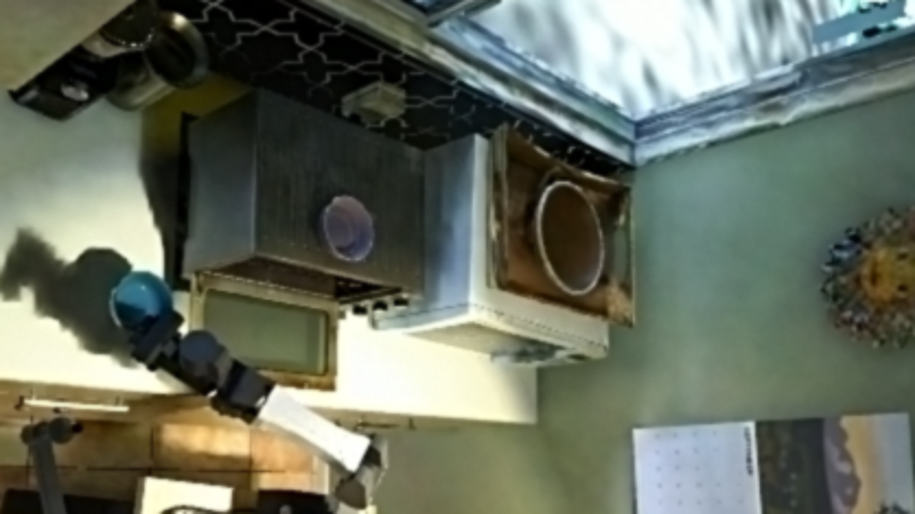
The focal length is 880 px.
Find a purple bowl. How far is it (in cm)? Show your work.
Location: (342, 239)
Endpoints: (345, 197), (345, 258)
Apparent size = 258 - 197 = 61 px
Physical size ≈ 10.9 cm
Distance from the camera = focal length * physical size / apparent size = 880 * 10.9 / 61 = 157.2 cm
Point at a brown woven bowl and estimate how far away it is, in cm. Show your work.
Location: (568, 246)
Endpoints: (556, 181), (578, 294)
Apparent size = sqrt((578 - 556)^2 + (294 - 181)^2) = 115 px
Physical size ≈ 25.5 cm
Distance from the camera = focal length * physical size / apparent size = 880 * 25.5 / 115 = 195.1 cm
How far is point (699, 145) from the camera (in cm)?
215.7
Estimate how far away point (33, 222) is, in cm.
145.7
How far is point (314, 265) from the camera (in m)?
1.551
